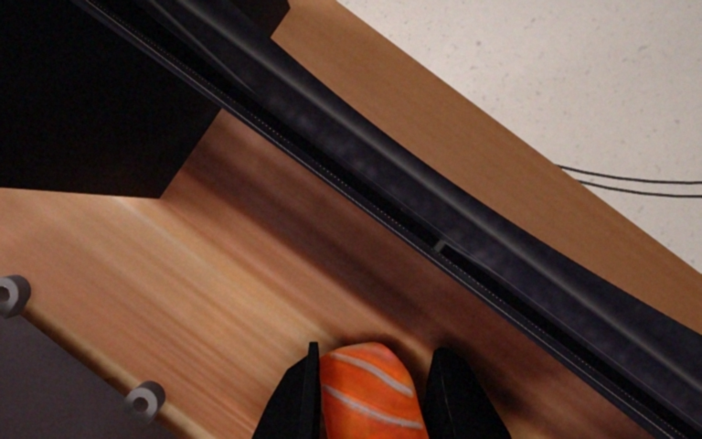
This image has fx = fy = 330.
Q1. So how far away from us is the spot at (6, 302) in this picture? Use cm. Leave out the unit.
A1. 12

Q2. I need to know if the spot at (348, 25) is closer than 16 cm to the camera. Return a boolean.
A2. True

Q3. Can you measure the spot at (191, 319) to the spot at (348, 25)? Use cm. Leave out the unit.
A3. 12

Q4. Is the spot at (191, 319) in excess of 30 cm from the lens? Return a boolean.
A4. False

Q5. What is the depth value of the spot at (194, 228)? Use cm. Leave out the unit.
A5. 12

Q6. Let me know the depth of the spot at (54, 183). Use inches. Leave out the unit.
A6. 3

